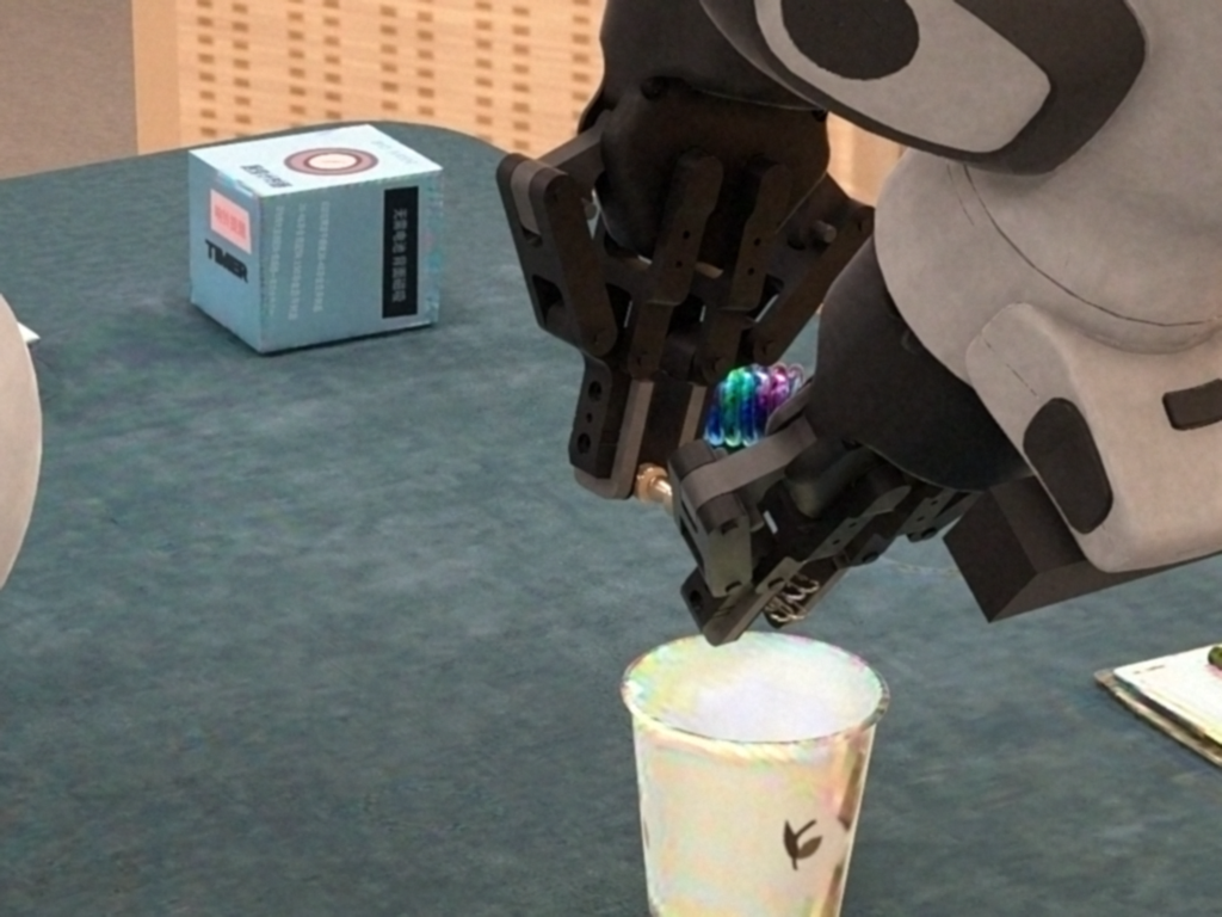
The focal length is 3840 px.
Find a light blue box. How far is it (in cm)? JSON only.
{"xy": [328, 274], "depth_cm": 161.3}
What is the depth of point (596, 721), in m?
1.291
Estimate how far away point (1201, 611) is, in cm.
138.9
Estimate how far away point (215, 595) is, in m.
1.381
